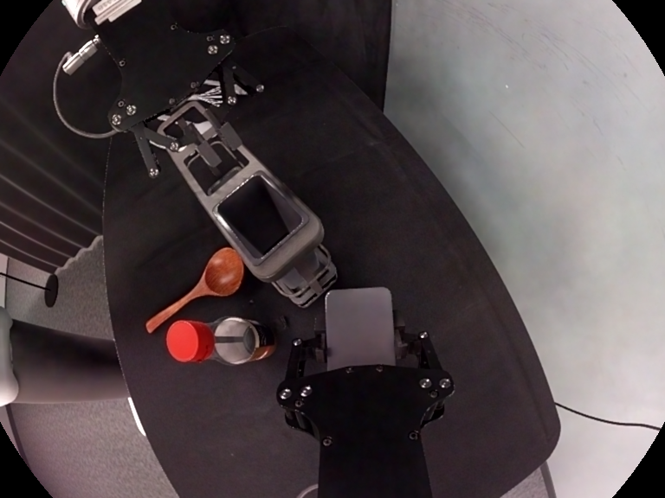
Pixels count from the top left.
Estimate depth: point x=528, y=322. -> 25.3 inches
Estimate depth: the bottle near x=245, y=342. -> 8.2 inches
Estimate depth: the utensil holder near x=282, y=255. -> 6.7 inches
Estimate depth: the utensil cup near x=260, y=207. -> 8.9 inches
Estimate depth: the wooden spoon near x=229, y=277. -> 13.0 inches
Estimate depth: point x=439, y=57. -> 19.6 inches
